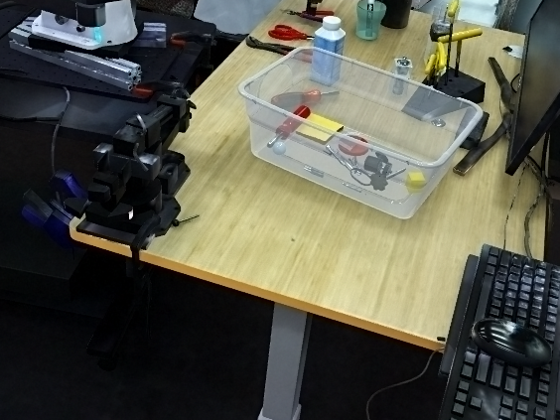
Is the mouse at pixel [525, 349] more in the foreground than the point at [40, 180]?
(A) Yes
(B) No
A

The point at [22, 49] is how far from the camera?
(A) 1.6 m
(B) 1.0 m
A

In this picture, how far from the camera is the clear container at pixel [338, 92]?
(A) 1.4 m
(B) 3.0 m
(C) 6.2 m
A

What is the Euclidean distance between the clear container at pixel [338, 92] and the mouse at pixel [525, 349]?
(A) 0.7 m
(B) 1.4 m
A

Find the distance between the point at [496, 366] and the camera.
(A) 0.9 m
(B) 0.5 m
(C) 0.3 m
A

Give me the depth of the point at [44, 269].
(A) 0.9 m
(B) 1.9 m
B

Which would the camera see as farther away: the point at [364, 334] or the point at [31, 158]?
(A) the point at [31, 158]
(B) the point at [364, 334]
A

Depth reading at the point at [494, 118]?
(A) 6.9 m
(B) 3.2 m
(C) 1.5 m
C

